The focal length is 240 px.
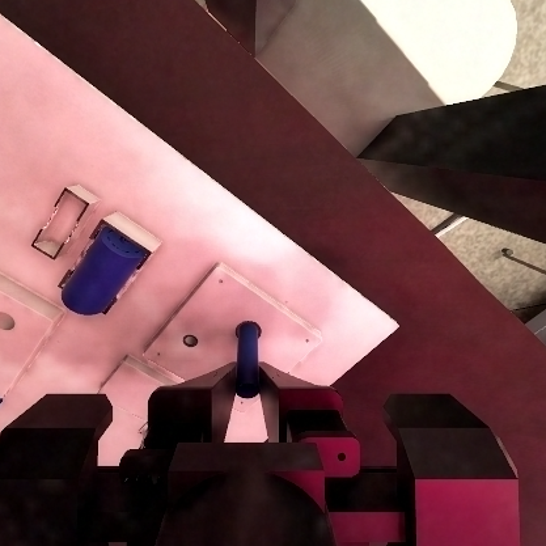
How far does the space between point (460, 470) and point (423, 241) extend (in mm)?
148

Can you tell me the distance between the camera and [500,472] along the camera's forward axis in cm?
10.5

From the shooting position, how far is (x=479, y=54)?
523mm

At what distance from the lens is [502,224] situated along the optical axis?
0.388m

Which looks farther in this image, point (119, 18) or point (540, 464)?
point (540, 464)

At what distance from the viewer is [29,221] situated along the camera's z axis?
0.162 m

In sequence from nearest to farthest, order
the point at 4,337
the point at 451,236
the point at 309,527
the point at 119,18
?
the point at 309,527
the point at 119,18
the point at 4,337
the point at 451,236

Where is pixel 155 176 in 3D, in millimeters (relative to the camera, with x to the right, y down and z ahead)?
(-85, -72, 154)

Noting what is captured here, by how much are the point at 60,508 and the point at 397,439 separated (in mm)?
116

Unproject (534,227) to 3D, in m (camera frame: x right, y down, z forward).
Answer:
(0.325, -0.071, 0.332)

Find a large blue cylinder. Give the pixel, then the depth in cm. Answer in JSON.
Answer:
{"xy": [98, 287], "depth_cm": 15.9}

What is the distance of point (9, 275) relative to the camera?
7.19 inches

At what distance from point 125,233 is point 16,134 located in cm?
9.9

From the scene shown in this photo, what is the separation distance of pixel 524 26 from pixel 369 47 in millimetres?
723

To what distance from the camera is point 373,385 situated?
28.2 centimetres

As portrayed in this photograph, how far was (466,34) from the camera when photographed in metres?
0.498

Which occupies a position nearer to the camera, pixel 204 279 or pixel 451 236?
pixel 204 279

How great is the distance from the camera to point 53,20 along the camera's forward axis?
0.343 feet
